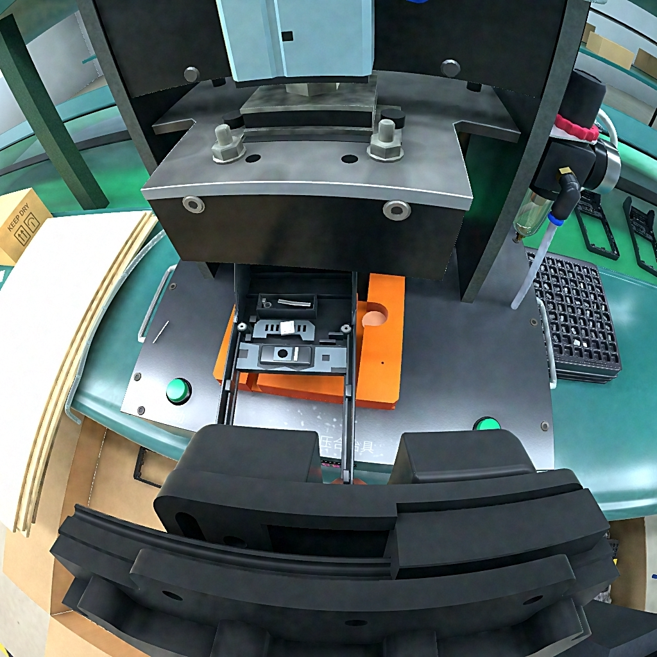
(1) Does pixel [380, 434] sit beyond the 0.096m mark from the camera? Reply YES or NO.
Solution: YES.
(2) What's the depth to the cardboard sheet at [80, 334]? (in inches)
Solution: About 13.6in from the camera.
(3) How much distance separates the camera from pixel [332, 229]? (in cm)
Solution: Pixel [332, 229] sits about 12.6cm away.
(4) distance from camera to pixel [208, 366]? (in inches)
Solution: Looks like 9.3in.
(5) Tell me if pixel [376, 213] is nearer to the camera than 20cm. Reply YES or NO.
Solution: YES.
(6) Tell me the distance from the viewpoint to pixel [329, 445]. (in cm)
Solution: 20.5cm.
